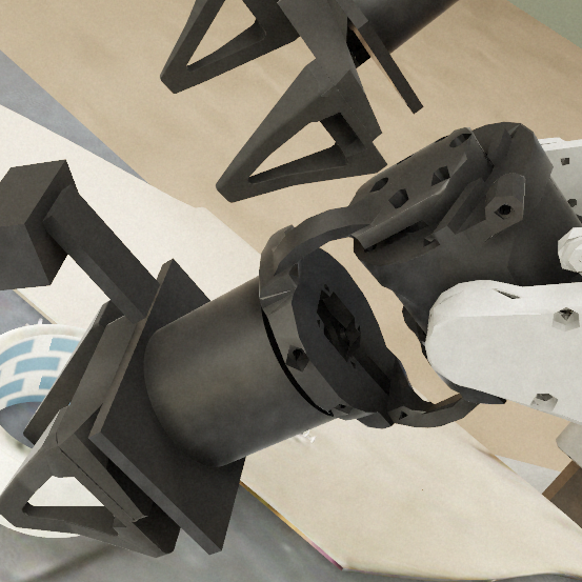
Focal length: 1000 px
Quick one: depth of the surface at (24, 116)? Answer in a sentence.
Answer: The camera is separated from the surface at (24, 116) by 69.5 centimetres.
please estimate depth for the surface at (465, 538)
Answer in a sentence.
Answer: By my estimate, the surface at (465, 538) is 54.2 centimetres from the camera.
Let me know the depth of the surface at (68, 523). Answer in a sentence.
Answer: The depth at the surface at (68, 523) is 38.5 centimetres.
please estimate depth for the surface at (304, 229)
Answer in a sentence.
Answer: The distance from the camera to the surface at (304, 229) is 30.8 centimetres.
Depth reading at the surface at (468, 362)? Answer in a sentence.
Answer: Along the camera's viewing axis, the surface at (468, 362) is 28.7 centimetres out.
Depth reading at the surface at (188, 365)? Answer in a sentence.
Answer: The camera sees the surface at (188, 365) at a depth of 34.1 centimetres.
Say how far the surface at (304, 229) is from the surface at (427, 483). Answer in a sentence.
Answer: Measured point to point, the surface at (304, 229) and the surface at (427, 483) are 29.3 centimetres apart.
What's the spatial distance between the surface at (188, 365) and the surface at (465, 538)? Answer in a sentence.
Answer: The distance separating the surface at (188, 365) and the surface at (465, 538) is roughly 26.3 centimetres.
